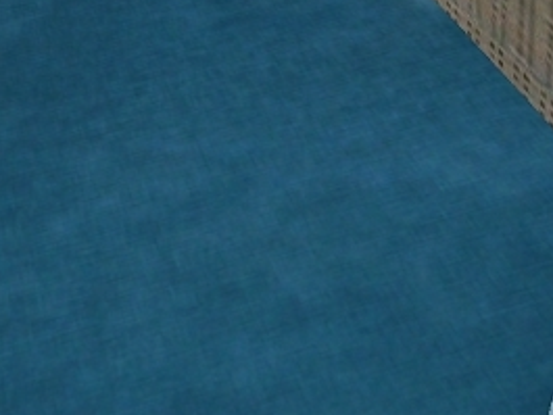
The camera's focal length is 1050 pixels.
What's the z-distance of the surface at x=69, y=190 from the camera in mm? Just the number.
397
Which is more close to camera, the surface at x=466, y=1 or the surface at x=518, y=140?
surface at x=518, y=140
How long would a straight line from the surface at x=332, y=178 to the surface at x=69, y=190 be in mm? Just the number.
100
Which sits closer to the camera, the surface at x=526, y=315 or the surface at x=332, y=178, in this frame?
surface at x=526, y=315
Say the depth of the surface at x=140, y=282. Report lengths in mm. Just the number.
352
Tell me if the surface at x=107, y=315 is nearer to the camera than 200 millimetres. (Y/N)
N
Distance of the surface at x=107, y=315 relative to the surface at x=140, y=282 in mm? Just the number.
18
